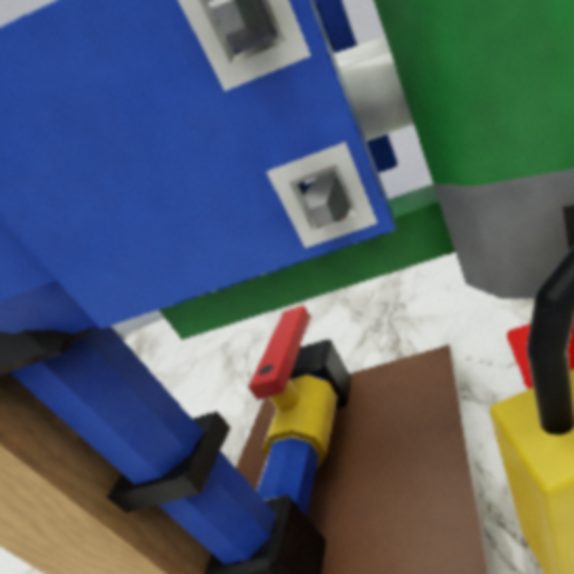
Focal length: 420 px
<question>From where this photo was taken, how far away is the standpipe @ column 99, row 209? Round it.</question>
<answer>roughly 0.09 m</answer>
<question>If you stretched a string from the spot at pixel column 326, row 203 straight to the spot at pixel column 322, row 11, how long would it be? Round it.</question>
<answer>roughly 0.07 m</answer>
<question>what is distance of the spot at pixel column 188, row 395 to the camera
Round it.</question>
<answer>roughly 0.47 m</answer>
